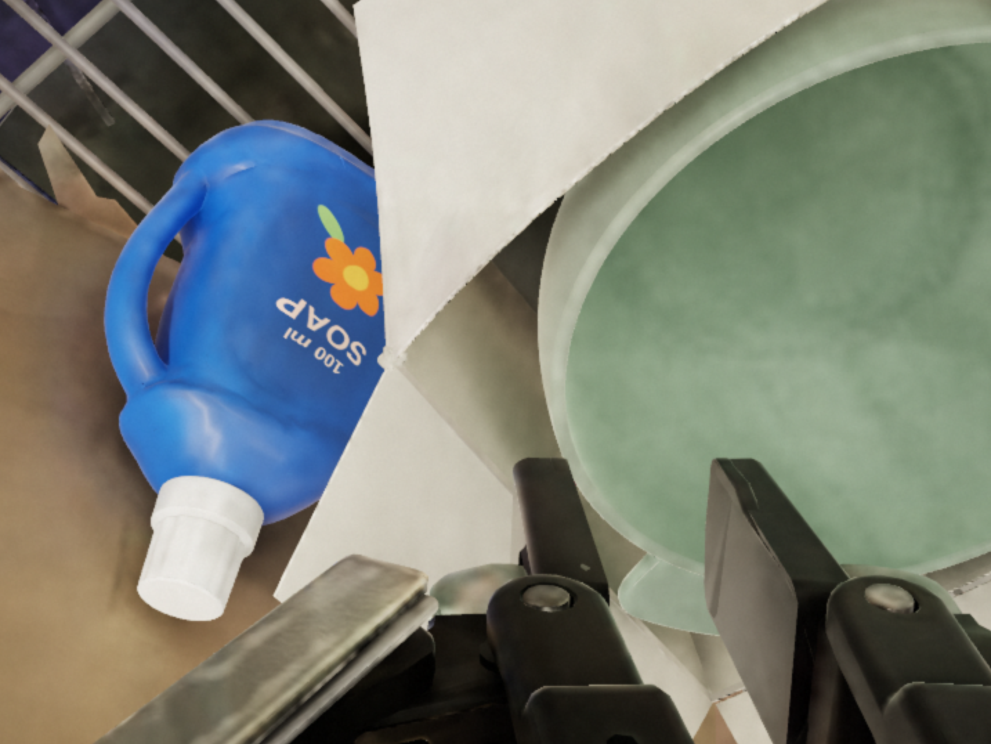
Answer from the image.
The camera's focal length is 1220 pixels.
How far is it, along the gripper's heading, from the fingertips to the blue detergent bottle? Answer in centimeters.
~11.4 cm
Check whether the end effector's approach axis comes within 4 cm of the surface at (292, 522). Yes or no?
no
Tell me if the tool tip is pointed at the blue detergent bottle with no more than 3 cm of miss. Yes or no?
no
In the hand cam, gripper up or down to aim squarely at the surface at (125, 562)?
down
Forward gap along the tool axis between gripper tips and the surface at (292, 522)? Answer in centimeters.
~13.4 cm
The surface at (125, 562): how far in front of the fingers, along the direction the hand points? Answer in centimeters.
~9.5 cm
